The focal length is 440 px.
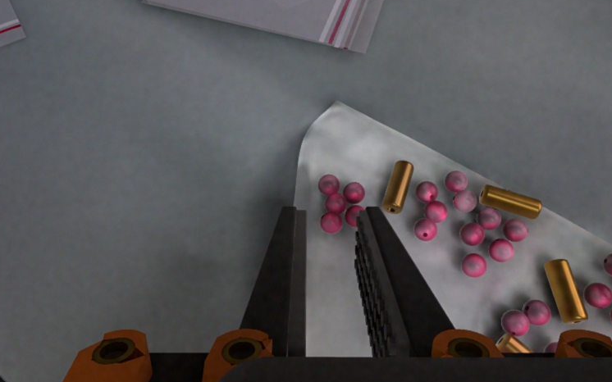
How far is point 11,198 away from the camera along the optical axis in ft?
0.539

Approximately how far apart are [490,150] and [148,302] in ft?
0.451

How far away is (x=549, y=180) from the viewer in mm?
167

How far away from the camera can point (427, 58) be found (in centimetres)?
19.6

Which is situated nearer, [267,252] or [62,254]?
[267,252]

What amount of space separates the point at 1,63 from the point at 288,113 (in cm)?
13.0

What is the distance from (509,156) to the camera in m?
0.172

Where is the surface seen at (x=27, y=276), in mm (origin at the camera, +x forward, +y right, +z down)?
(150, -94, 29)

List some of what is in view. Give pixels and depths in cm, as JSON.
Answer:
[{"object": "empty clear zip bag", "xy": [375, 0], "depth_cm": 20.7}, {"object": "pink bead", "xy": [331, 222], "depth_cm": 14.7}, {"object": "gold tube", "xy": [503, 201], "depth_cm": 15.2}]

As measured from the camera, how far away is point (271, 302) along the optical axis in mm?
86

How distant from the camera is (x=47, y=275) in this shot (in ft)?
0.493

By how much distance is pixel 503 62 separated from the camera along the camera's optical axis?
0.195 m

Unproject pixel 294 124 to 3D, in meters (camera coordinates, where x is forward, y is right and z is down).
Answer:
(0.180, -0.004, -0.027)

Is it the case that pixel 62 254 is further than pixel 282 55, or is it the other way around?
pixel 282 55

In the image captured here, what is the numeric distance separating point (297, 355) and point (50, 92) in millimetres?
170

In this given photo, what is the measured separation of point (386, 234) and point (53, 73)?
16.5 cm

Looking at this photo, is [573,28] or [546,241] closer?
[546,241]

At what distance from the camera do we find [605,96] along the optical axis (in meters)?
0.186
